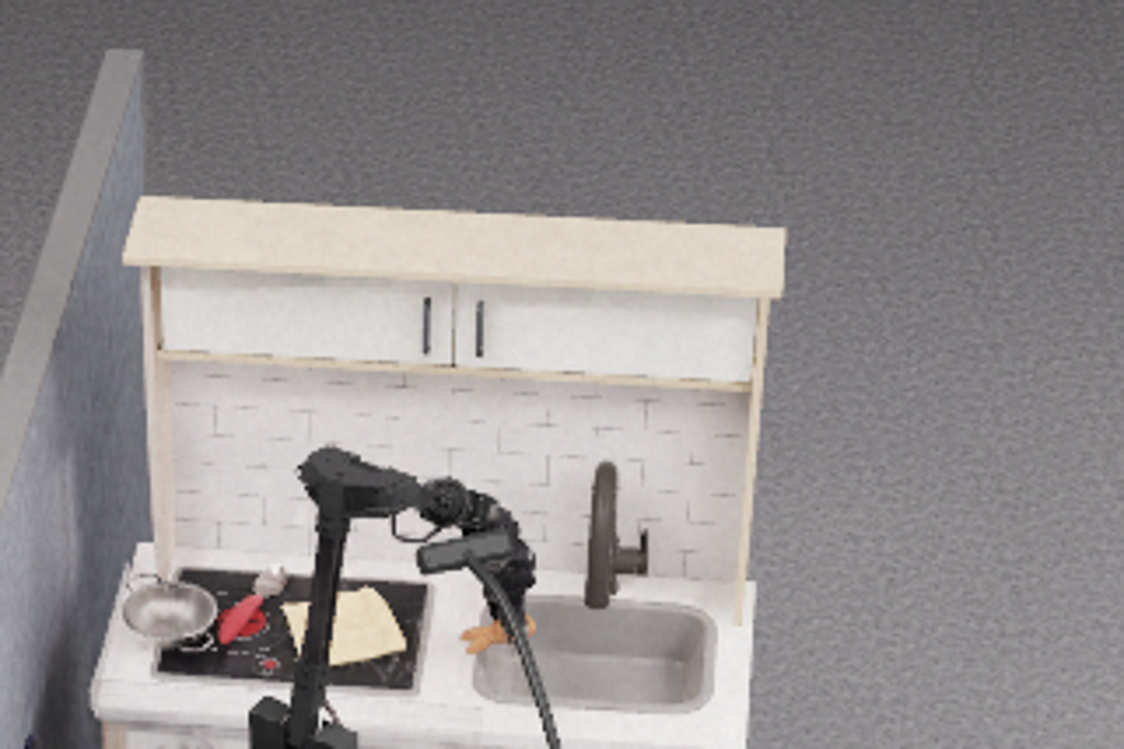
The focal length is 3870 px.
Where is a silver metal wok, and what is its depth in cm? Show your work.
Location: (173, 603)
Edges: (123, 606), (216, 619)
Span in pixels = √((216 − 123)² + (619 − 606)²) = 94 px
Physical span ≈ 9.9 cm
Distance from the camera = focal length × physical span ÷ span in pixels = 3870 × 9.9 ÷ 94 = 407.6 cm
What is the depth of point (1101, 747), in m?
4.83
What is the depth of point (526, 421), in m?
3.98
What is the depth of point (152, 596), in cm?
406.0
